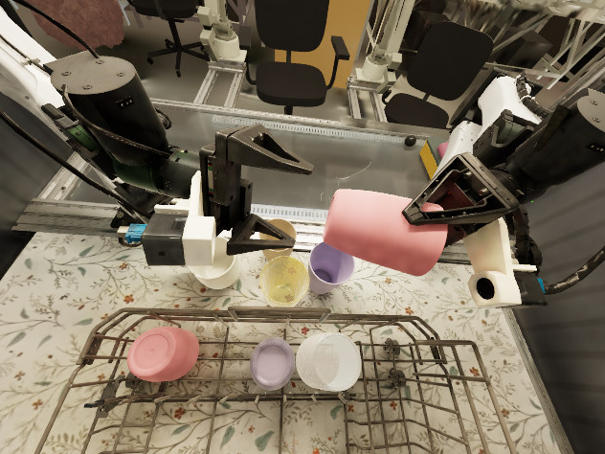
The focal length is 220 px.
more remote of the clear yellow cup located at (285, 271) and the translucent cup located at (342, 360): The clear yellow cup
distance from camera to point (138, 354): 29.5 cm
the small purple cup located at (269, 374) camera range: 30.2 cm
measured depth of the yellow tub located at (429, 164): 74.5 cm
